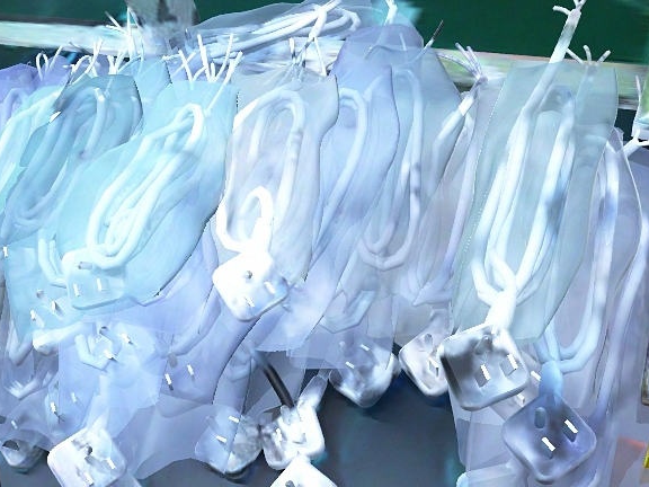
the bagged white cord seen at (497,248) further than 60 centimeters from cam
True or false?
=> False
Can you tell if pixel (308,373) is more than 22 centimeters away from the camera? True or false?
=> True
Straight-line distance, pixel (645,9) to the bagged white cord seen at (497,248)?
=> About 35.5 centimeters
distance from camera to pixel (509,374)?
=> About 33.7 centimeters
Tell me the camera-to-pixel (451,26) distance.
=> About 65.1 centimeters
